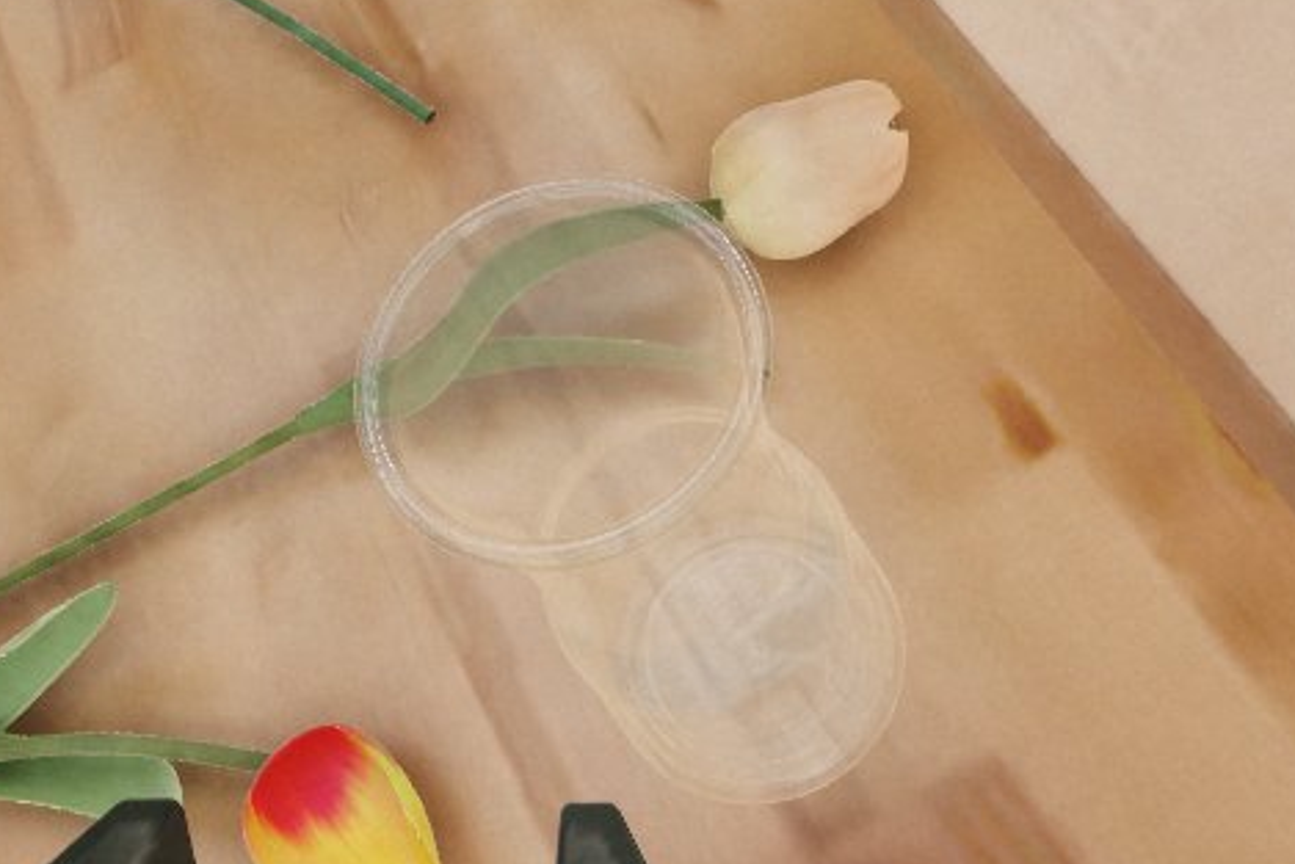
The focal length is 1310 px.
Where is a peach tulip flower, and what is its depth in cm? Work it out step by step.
Location: (760, 186)
Edge pixels: (763, 105), (850, 228)
Span in the image = √((850 - 763)² + (228 - 105)²) = 151 px
True span ≈ 3.2 cm
Distance = focal length × true span / span in the image = 1310 × 3.2 / 151 = 27.8 cm
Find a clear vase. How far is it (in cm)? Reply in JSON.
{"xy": [559, 412], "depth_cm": 18.1}
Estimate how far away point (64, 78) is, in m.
0.37
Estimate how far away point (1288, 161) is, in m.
0.12
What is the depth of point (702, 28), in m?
0.32
